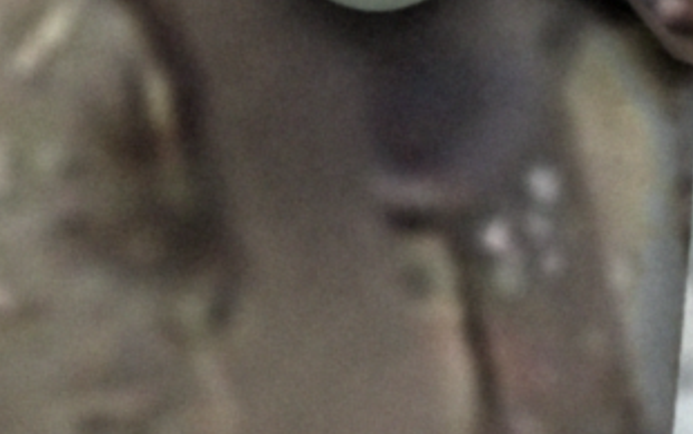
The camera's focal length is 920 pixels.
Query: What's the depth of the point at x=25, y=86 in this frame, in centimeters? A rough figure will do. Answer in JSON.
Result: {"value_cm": 16}
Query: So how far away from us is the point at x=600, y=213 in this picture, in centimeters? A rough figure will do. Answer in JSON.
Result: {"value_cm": 16}
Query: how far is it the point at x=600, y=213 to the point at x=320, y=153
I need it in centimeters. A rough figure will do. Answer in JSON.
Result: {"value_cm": 5}
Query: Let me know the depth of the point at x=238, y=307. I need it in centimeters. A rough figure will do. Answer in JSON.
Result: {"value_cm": 16}
